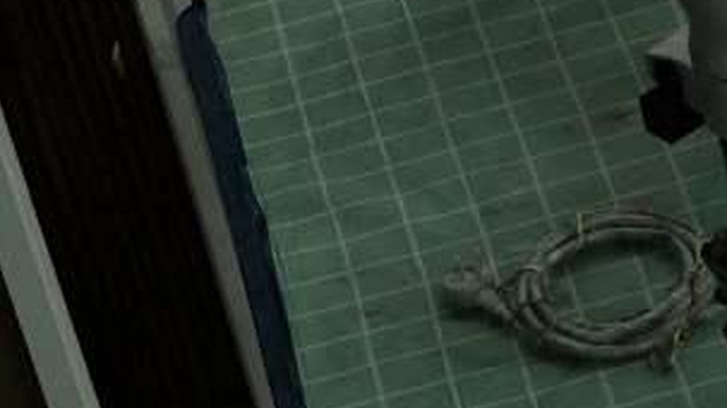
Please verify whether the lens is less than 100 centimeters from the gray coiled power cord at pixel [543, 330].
No.
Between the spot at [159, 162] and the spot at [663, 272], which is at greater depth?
The spot at [159, 162].
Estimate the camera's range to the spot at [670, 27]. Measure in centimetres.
290 centimeters.
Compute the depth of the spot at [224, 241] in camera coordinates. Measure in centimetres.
338 centimeters.
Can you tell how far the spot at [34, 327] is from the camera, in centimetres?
145 centimeters.
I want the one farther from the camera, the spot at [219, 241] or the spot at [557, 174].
The spot at [219, 241].
